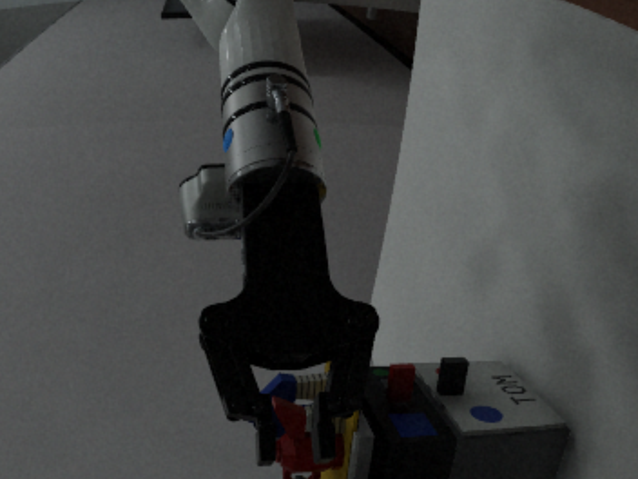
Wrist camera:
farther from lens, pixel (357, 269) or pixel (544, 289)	Pixel (357, 269).
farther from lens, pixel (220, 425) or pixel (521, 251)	Pixel (220, 425).
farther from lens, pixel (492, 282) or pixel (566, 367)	Pixel (492, 282).
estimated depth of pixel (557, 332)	42.7 cm.
